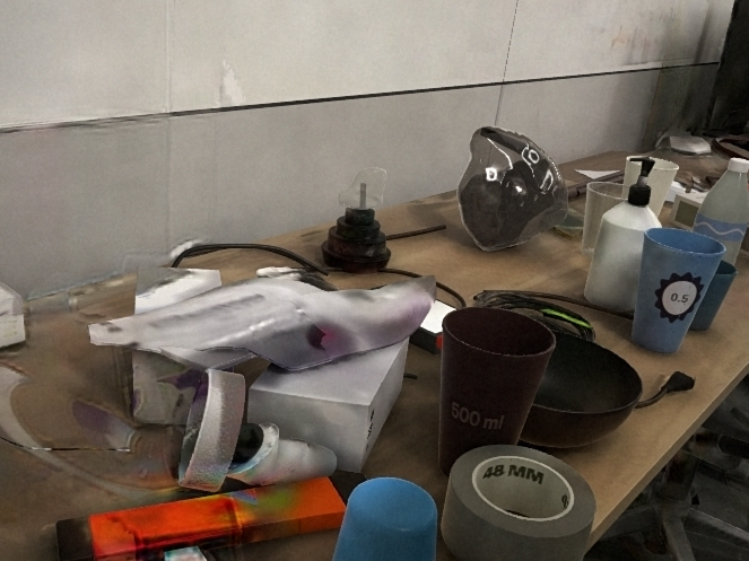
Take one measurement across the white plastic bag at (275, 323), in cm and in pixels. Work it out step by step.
Real span ≈ 30.7 cm
Opposite edges: (87, 326), (422, 322)
Span in the image = √((422 − 87)² + (326 − 322)²) = 335 px
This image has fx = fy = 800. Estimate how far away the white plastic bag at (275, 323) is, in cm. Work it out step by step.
Depth = focal length × real span ÷ span in the image = 800 × 30.7 ÷ 335 = 73.3 cm
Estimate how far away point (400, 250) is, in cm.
119.1
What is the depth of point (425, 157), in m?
1.429
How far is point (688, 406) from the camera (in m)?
0.841
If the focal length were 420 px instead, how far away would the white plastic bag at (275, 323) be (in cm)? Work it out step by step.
Depth = focal length × real span ÷ span in the image = 420 × 30.7 ÷ 335 = 38.5 cm
